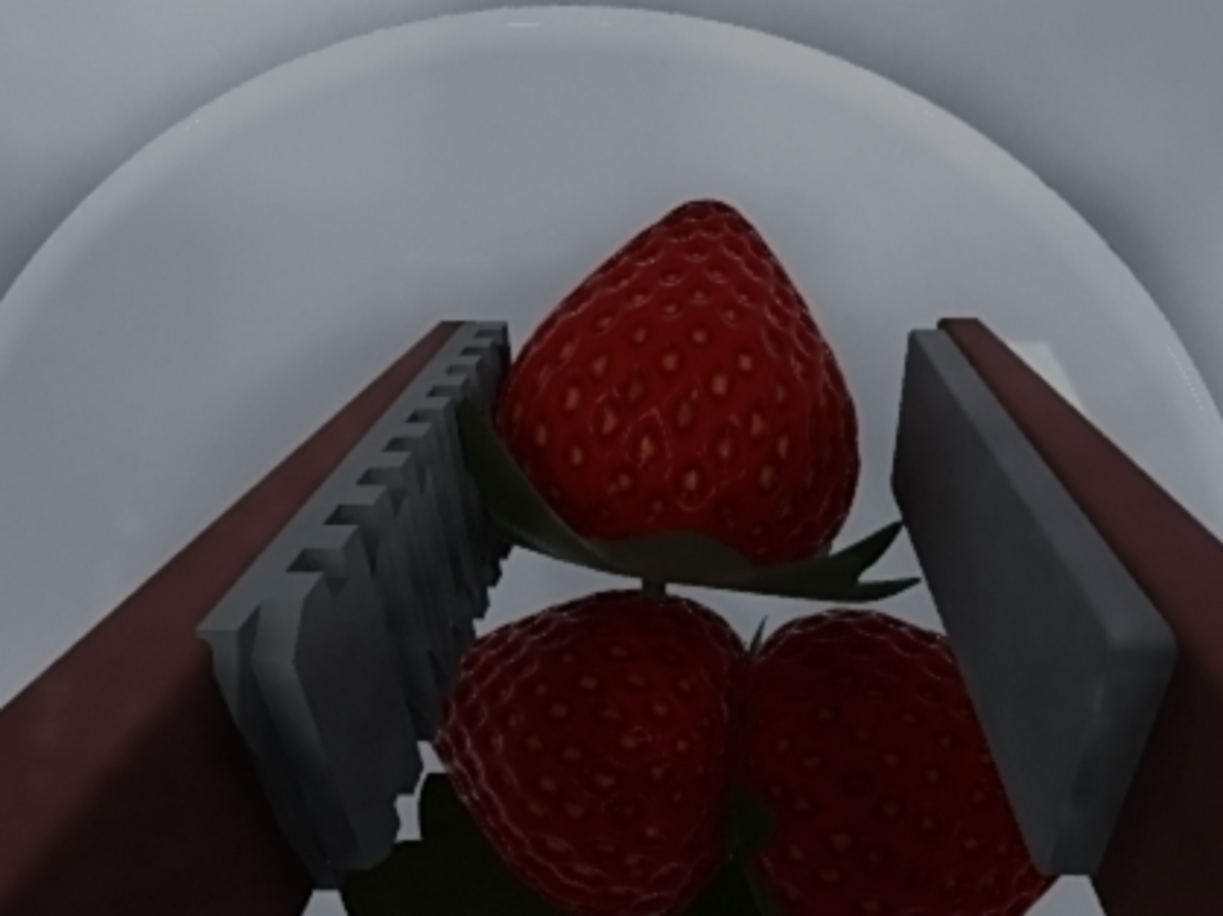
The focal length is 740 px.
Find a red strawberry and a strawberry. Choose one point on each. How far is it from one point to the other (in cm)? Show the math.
Red strawberry: pixel (614, 421), depth ≈ 5.7 cm
Strawberry: pixel (909, 765), depth ≈ 6.3 cm
Offset across the image ≈ 3.9 cm
Depth offset = 6.3 - 5.7 = 0.6 cm
Total distance = √(offset across the image² + depth offset²) = √(3.9² + 0.6²) = 3.9 cm
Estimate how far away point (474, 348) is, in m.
0.06
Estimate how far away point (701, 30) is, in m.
0.07
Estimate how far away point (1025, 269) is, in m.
0.08
